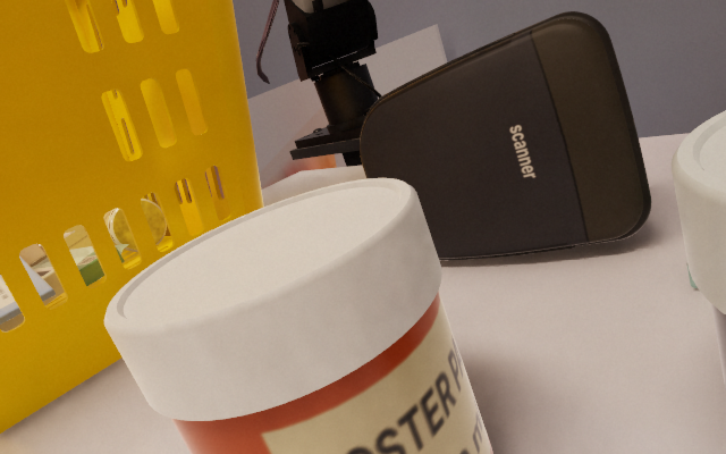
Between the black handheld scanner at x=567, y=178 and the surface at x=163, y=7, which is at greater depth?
surface at x=163, y=7
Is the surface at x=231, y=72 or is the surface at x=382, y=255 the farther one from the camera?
surface at x=231, y=72
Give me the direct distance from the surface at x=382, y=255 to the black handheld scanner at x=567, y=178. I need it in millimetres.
105
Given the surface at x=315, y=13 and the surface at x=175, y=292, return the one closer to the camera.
surface at x=175, y=292
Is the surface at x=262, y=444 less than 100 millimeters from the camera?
Yes.
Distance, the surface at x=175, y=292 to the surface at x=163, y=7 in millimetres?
270
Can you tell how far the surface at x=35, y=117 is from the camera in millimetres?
184
